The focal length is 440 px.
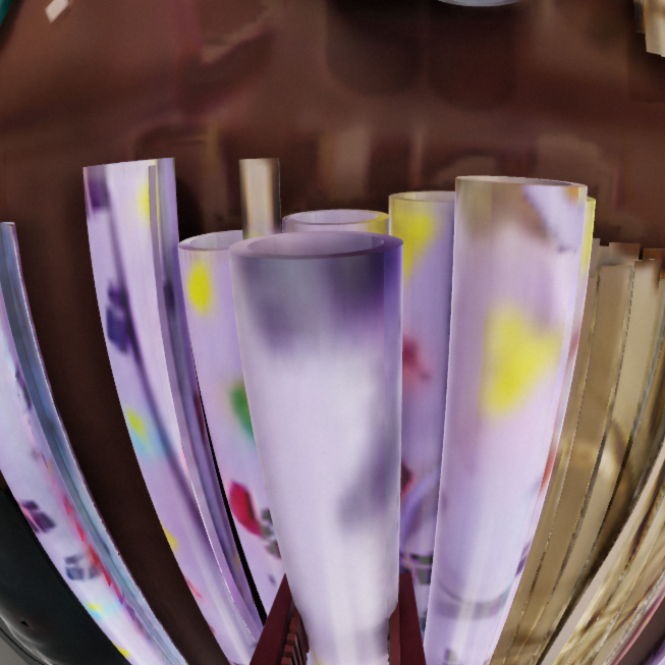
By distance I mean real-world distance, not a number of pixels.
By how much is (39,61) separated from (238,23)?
0.281 ft

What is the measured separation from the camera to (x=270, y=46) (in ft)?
0.380

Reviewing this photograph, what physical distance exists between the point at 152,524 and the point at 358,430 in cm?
18.1

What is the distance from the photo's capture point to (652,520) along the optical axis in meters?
0.163

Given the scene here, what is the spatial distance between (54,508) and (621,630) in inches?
13.21

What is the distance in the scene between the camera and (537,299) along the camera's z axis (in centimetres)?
7.8

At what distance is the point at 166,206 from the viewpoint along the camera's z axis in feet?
0.370

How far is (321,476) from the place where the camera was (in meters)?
0.073

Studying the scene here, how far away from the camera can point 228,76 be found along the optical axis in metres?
0.120

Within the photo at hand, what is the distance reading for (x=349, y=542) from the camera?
0.264 feet

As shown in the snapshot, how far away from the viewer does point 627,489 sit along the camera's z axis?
151mm

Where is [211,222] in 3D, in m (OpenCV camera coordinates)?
(-0.039, -0.034, 0.135)

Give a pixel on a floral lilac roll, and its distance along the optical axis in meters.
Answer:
(305, 320), 0.062 meters

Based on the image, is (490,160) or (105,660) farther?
(105,660)

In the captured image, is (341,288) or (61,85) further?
(61,85)

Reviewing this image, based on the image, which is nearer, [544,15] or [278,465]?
[278,465]

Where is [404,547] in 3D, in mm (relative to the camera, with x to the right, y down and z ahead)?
(24, 79, 148)

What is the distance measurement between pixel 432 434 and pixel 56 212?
15.2cm
